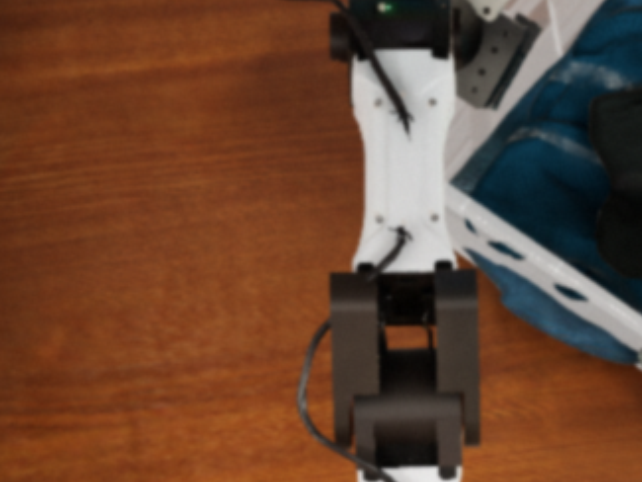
How much distance separates the camera from the spot at [295, 232]?
Answer:
9.7 ft
The spot at [245, 66] — depth?
Answer:
9.9 ft
How far is the spot at [477, 160] from the spot at [295, 232]?
Answer:
0.5 ft
Is the camera more than 6 ft away from the spot at [477, 160]? Reply YES or NO.
Answer:
YES
Find the distance between the spot at [115, 153] and the camera.
Answer:
9.8 ft
Give me the range from the camera to the spot at [218, 301].
Answer:
9.6 ft
Tell me the distance between the spot at [633, 265] and the spot at [218, 301].
Answer:
1.1 ft
